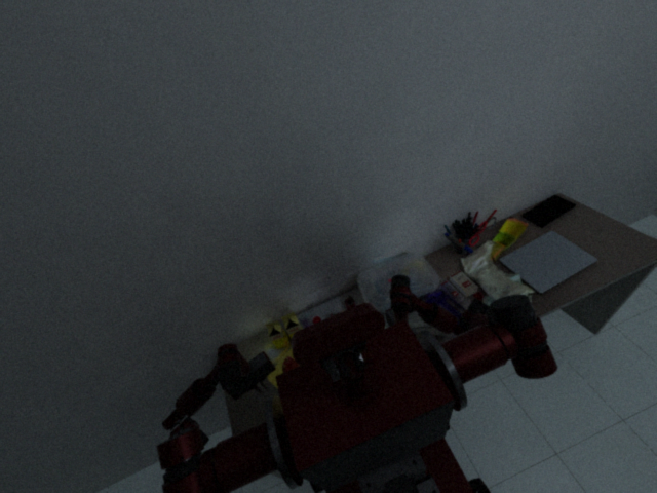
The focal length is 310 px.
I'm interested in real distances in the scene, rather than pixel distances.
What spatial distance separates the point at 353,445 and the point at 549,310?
105.0 cm

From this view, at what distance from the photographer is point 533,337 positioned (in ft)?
2.215

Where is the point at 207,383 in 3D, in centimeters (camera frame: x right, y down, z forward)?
(-34.8, 39.5, 90.9)

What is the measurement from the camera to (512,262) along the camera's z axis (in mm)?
1370

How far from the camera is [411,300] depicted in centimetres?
99.8

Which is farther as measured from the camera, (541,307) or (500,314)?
(541,307)

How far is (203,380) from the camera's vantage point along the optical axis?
92.6 centimetres

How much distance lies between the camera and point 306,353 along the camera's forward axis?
1.617 feet

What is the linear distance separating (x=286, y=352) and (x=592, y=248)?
1.385 m

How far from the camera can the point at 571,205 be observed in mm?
1520

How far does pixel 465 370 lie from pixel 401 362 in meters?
0.146

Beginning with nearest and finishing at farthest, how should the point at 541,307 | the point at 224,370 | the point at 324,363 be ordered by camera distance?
the point at 324,363, the point at 224,370, the point at 541,307

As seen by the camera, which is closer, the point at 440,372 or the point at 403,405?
the point at 403,405

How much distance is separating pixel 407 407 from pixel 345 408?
0.372ft

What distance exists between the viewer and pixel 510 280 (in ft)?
4.232

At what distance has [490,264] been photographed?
137.2 centimetres

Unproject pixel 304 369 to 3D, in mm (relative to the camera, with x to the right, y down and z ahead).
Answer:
(-51, 257, 660)
